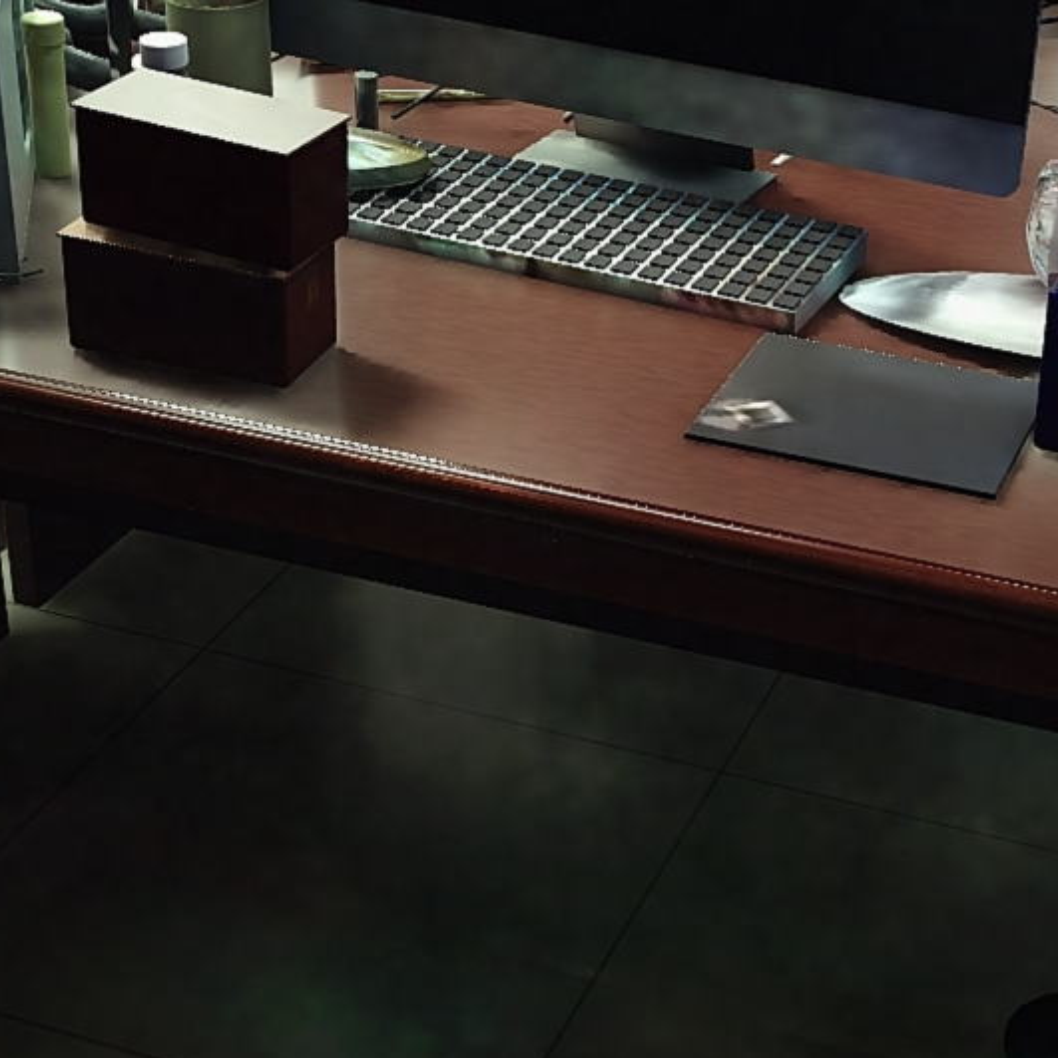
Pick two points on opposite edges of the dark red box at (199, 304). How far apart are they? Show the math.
Real span ≈ 16.7 cm
Edges: (65, 291), (336, 318)
Apparent span = sqrt((336 - 65)^2 + (318 - 291)^2) = 272 px
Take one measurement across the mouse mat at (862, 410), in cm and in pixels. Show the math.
Real span ≈ 19.2 cm
Edges: (725, 383), (1023, 443)
Apparent span = sqrt((1023 - 725)^2 + (443 - 383)^2) = 304 px
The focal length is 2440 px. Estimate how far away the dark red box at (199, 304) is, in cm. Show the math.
Depth = focal length * real span / apparent span = 2440 * 16.7 / 272 = 149.8 cm
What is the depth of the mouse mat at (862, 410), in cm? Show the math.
Depth = focal length * real span / apparent span = 2440 * 19.2 / 304 = 154.1 cm
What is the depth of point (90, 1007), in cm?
215.5
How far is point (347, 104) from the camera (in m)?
1.951
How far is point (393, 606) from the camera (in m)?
2.767
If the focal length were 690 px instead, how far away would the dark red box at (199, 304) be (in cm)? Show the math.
Depth = focal length * real span / apparent span = 690 * 16.7 / 272 = 42.4 cm
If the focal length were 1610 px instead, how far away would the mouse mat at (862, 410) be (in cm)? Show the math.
Depth = focal length * real span / apparent span = 1610 * 19.2 / 304 = 101.7 cm
